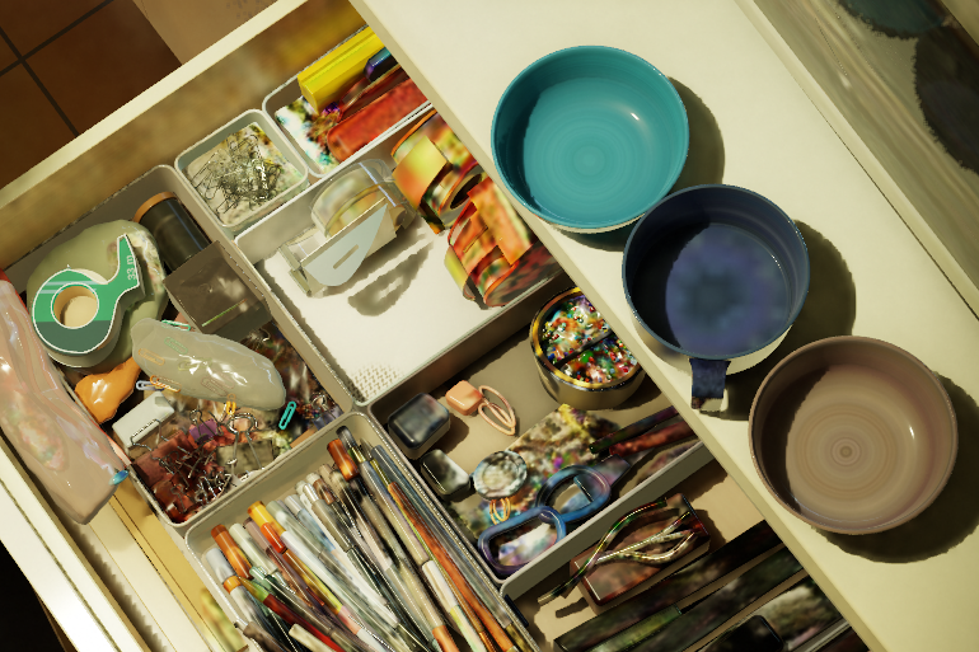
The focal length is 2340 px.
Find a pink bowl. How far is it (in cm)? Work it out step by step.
Pixel: (871, 451)
Edges: (747, 435), (958, 435)
Size in pixels = 958 - 747 = 211 px
True size ≈ 11.8 cm
Depth = focal length · true size / size in pixels = 2340 · 11.8 / 211 = 130.9 cm
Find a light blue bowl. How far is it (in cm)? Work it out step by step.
Pixel: (570, 122)
Edges: (522, 204), (658, 68)
Size in pixels = √((658 - 522)² + (204 - 68)²) = 192 px
True size ≈ 11.4 cm
Depth = focal length · true size / size in pixels = 2340 · 11.4 / 192 = 138.9 cm
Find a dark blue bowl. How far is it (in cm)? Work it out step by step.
Pixel: (727, 280)
Edges: (648, 348), (779, 205)
Size in pixels = √((779 - 648)² + (348 - 205)²) = 194 px
True size ≈ 11.2 cm
Depth = focal length · true size / size in pixels = 2340 · 11.2 / 194 = 135.1 cm
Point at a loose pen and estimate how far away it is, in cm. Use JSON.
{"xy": [392, 507], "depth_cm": 154.1}
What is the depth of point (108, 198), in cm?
160.8
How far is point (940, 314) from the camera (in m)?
1.382
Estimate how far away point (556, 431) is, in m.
1.583
